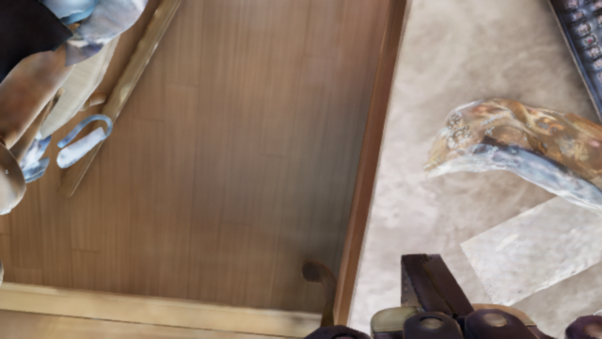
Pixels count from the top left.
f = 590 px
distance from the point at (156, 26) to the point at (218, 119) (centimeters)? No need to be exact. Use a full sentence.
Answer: Taking depth into account, the point at (156, 26) and the point at (218, 119) are 19 cm apart.
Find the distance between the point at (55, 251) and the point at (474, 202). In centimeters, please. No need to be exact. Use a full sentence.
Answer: The estimated distance from the point at (474, 202) to the point at (55, 251) is 91 cm.
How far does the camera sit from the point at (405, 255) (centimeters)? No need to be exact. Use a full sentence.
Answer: The depth of the point at (405, 255) is 16 cm.
